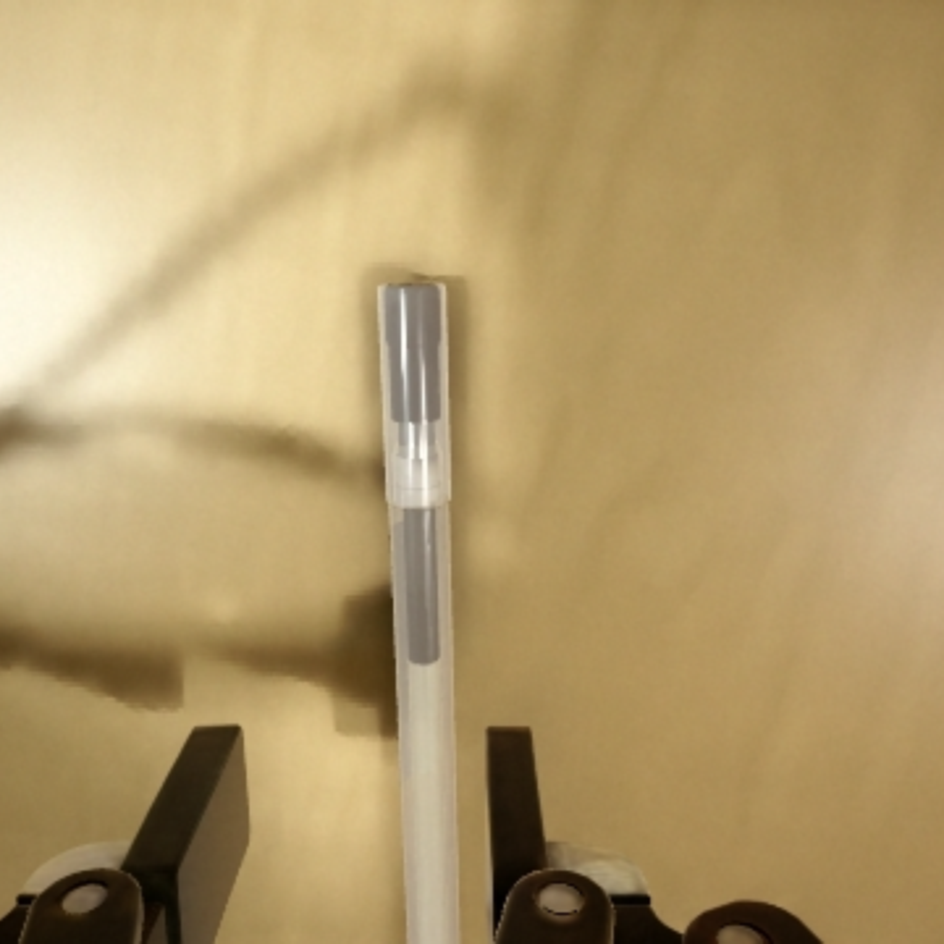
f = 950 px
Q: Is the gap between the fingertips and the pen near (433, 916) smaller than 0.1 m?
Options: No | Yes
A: Yes
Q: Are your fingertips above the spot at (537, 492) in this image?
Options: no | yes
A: no
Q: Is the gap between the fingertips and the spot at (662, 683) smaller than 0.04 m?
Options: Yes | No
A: No
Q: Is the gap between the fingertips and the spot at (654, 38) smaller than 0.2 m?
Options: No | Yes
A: Yes
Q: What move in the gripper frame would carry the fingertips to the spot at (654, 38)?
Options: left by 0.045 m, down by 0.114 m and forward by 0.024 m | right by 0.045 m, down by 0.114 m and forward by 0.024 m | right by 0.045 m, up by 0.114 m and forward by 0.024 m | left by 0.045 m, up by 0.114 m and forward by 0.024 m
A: right by 0.045 m, up by 0.114 m and forward by 0.024 m
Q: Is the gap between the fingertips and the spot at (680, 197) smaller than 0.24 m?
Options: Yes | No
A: Yes
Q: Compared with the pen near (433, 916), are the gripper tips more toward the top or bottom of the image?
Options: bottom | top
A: top
